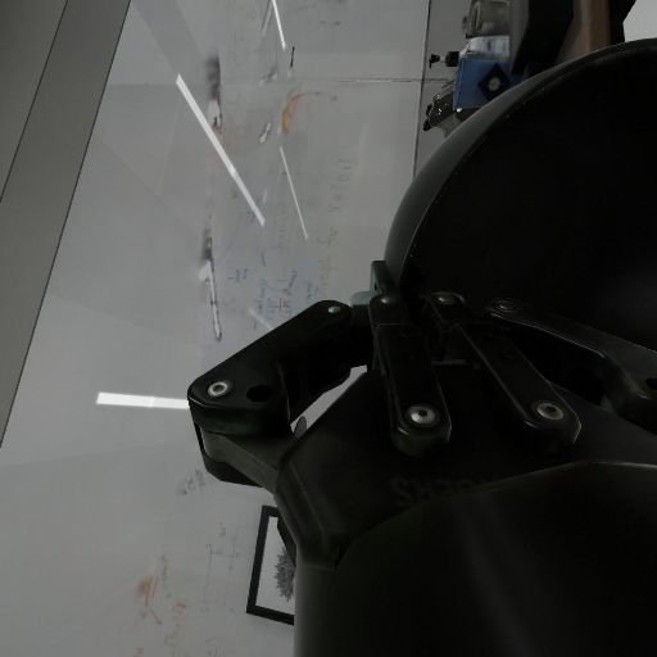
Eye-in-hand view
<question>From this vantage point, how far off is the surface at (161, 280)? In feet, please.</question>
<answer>Around 4.1 feet.</answer>
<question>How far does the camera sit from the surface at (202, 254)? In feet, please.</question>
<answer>4.1 feet.</answer>
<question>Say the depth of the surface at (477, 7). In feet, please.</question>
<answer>It's 2.8 feet away.</answer>
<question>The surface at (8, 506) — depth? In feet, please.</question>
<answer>Depth: 3.7 feet.</answer>
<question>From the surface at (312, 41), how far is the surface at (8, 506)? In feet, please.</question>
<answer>It comes to 6.1 feet.</answer>
